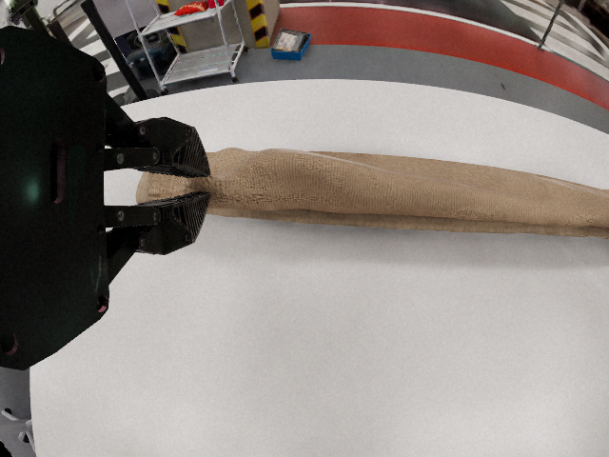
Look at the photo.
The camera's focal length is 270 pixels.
The red package located at (190, 8) lies at roughly 1149mm from the camera.
The camera depth at the rack located at (196, 69) is 1527mm.
In camera coordinates, the tan towel located at (561, 208) has a depth of 180mm.
The post located at (145, 95) has a depth from the camera of 1513mm.
Seen from the camera, the container located at (300, 45) lies at a depth of 1547mm.
The camera sees the point at (255, 168) at a depth of 198mm.
